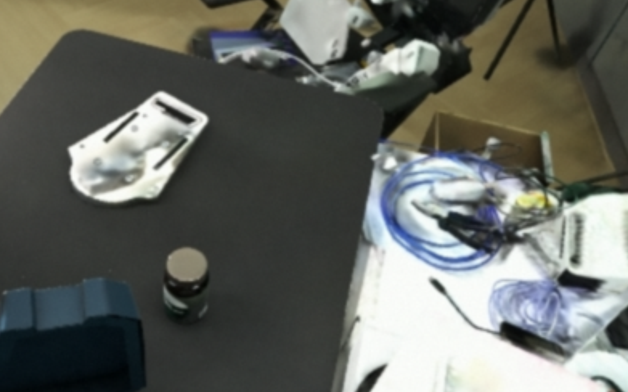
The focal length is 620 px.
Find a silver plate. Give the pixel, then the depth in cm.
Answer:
(103,158), 103.5 cm

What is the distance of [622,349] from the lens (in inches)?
37.84

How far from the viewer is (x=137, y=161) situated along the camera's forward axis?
3.425 ft

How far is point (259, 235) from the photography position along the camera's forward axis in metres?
1.018

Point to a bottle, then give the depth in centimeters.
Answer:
(196, 298), 83.6 centimeters

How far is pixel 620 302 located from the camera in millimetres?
1096

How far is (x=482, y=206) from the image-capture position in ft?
3.887

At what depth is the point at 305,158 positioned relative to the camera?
3.772ft

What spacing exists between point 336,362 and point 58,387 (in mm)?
384

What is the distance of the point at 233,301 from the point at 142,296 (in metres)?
0.138

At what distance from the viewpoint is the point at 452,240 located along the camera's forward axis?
44.04 inches

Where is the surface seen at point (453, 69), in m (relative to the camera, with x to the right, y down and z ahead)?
(0.409, -0.374, 1.902)

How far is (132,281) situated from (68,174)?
24.9 cm

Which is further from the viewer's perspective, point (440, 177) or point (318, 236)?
point (440, 177)

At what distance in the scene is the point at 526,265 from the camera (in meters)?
1.112

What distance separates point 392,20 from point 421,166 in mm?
884

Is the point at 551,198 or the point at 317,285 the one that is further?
the point at 551,198

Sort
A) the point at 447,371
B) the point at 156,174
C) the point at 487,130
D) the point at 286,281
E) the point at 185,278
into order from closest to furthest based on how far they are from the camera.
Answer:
the point at 447,371 < the point at 185,278 < the point at 286,281 < the point at 156,174 < the point at 487,130

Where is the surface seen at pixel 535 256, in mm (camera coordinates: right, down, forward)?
(382, 105, 1129)
